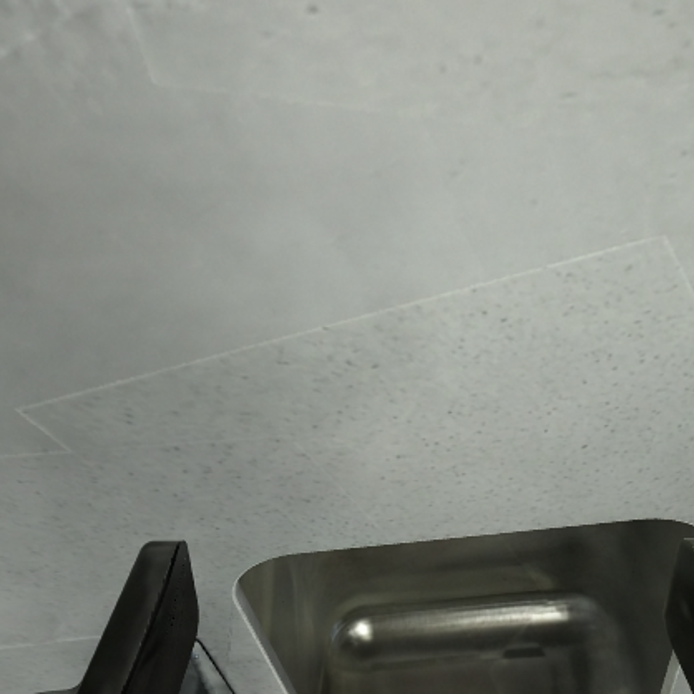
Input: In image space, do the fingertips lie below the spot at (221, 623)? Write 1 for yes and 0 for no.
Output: 0.
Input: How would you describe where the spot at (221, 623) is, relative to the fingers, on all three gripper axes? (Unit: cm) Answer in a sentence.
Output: Relative to the jaws and in their own frame, the spot at (221, 623) is 10.4 centimetres left, 24.7 centimetres down and 18.7 centimetres forward.
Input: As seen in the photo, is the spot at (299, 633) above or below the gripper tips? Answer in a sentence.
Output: In the photo, the spot at (299, 633) is below the gripper tips.
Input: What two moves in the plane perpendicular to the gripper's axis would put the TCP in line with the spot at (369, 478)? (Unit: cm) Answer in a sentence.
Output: Aligning the claw with the spot at (369, 478) in gripper coordinates takes 1.5 centimetres left and 11.4 centimetres down.
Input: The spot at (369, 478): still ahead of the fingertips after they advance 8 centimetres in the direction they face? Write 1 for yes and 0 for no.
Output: 1
